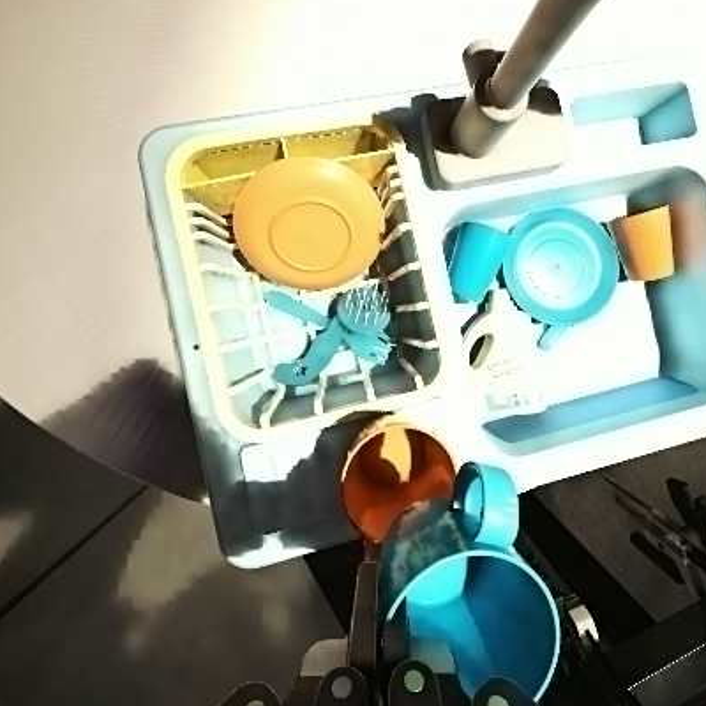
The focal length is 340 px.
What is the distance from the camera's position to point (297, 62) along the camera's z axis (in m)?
0.28

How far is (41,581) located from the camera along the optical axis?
2.121 feet

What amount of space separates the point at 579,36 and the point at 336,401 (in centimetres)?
41.3

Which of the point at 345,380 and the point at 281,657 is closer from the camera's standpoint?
the point at 345,380

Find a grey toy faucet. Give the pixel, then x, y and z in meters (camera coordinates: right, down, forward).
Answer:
[533, 129], at (0.112, -0.137, 0.175)

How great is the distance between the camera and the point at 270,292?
257mm

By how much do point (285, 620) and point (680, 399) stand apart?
4.182ft

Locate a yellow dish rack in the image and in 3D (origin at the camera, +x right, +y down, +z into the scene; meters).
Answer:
(350, 143), at (0.002, -0.141, 0.207)

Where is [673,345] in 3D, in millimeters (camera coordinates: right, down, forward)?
(276, -10, 261)

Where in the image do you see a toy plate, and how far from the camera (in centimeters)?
[323, 242], 22.2 centimeters

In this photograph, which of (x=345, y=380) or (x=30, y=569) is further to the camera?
(x=30, y=569)

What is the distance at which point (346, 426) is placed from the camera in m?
0.21

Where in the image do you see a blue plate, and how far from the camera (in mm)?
(569, 247), 254 mm

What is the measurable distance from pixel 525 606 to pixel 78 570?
803 mm

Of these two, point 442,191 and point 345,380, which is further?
point 345,380

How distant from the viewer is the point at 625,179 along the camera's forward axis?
0.667 ft

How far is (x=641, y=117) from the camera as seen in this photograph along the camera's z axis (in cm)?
21.6

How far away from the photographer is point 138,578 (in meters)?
0.80

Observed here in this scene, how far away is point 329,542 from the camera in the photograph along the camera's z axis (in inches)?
8.98

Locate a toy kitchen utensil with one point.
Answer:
[362, 320]

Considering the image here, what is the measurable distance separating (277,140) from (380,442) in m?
0.19

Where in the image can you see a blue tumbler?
(466, 277)

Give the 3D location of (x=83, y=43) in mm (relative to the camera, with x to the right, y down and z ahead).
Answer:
(-221, -265, 277)
